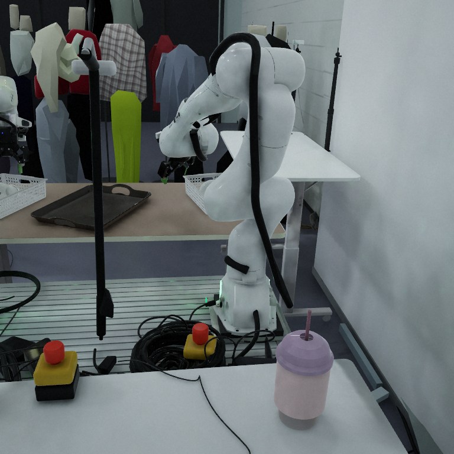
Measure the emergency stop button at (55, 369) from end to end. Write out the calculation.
Real size ≈ 11.8 cm
Opposite edges: (54, 340), (58, 400)
Size in pixels = √((58 - 54)² + (400 - 340)²) = 60 px
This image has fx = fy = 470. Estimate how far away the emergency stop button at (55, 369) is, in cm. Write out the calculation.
Distance = focal length · real size / size in pixels = 470 · 11.8 / 60 = 92.4 cm
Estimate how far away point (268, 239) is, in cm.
124.9
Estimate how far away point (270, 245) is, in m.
1.266
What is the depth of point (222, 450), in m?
0.848
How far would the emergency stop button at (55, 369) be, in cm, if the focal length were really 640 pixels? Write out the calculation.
Distance = focal length · real size / size in pixels = 640 · 11.8 / 60 = 125.9 cm
